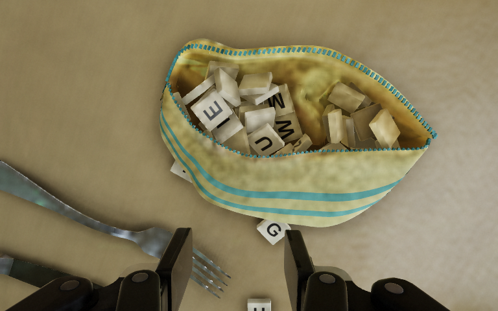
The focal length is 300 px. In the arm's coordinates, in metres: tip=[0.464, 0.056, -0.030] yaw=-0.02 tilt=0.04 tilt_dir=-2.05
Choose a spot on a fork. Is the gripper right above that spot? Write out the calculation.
Fork: at (24, 188)
Going straight down, the gripper lands at: (244, 208)
Offset right in the image ≈ -0.163 m
Offset up in the image ≈ 0.002 m
Image right, in the arm's axes = (cos(yaw), sin(yaw)) = (cos(-0.02), sin(-0.02)) = (1.000, -0.020)
Image up, in the arm's axes = (-sin(yaw), cos(yaw)) = (0.020, 1.000)
Move = offset right * image right + offset up * image up = -0.163 * (1.000, -0.020) + 0.002 * (0.020, 1.000) = (-0.163, 0.005) m
Target = tip + move = (0.464, 0.056) + (-0.163, 0.005) = (0.301, 0.061) m
Distance to move = sqrt((-0.163)^2 + 0.005^2) = 0.163 m
Lined up (within 0.02 m)? 0.163 >= 0.02, so no
